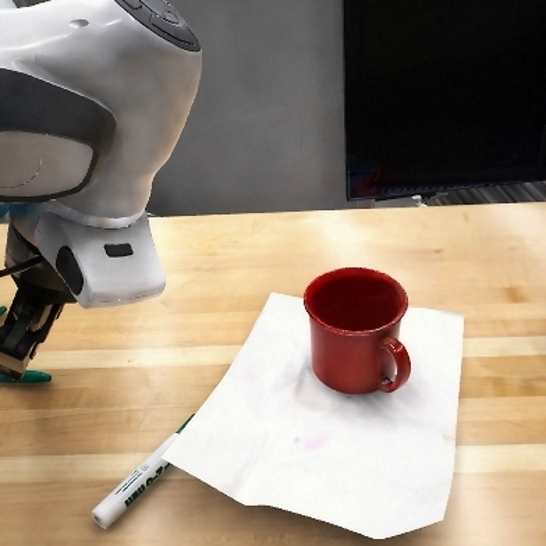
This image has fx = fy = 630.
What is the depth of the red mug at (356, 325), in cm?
57.0
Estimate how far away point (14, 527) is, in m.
0.48
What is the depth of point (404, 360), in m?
0.51
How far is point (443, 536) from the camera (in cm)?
45.8
